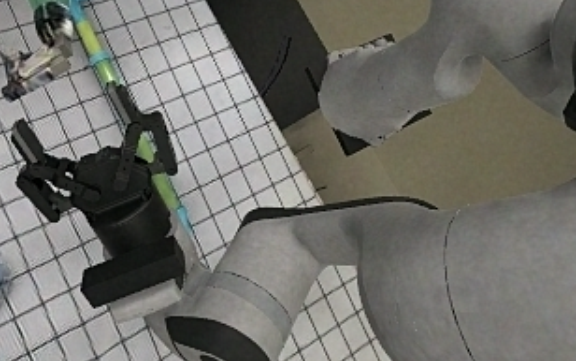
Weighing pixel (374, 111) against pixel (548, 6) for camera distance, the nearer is pixel (548, 6).
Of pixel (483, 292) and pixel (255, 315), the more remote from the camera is pixel (255, 315).
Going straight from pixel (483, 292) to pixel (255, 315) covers 9.2 inches.
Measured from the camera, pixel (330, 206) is 18.0 inches away.
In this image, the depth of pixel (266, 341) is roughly 17.2 inches.
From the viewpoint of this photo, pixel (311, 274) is 19.7 inches away.
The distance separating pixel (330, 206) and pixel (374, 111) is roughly 12.9 inches.
